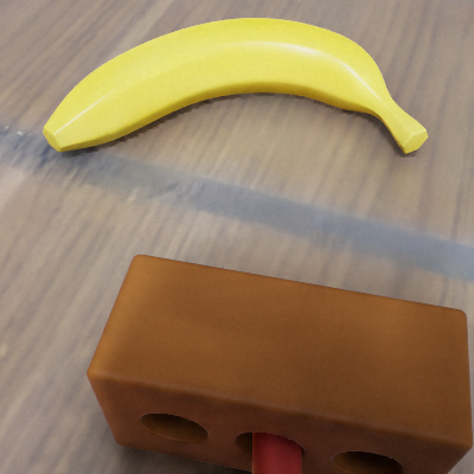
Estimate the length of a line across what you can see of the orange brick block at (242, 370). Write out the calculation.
Actual size ≈ 9.8 cm
Opposite edges: (97, 345), (471, 410)
Apparent size = √((471 − 97)² + (410 − 345)²) = 380 px
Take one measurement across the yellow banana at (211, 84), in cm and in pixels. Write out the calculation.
Actual size ≈ 14.3 cm
Opposite edges: (77, 84), (386, 86)
Apparent size = √((386 − 77)² + (86 − 84)²) = 309 px
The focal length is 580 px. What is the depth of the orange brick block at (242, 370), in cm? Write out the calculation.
Distance = focal length × actual size / apparent size = 580 × 9.8 / 380 = 15.0 cm
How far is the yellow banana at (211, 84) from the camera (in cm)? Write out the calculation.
Distance = focal length × actual size / apparent size = 580 × 14.3 / 309 = 26.8 cm
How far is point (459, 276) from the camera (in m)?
0.24
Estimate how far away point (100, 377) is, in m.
0.15
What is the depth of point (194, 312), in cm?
16.1
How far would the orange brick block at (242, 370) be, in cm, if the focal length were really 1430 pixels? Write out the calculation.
Distance = focal length × actual size / apparent size = 1430 × 9.8 / 380 = 36.9 cm
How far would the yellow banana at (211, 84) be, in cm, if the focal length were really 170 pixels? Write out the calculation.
Distance = focal length × actual size / apparent size = 170 × 14.3 / 309 = 7.9 cm
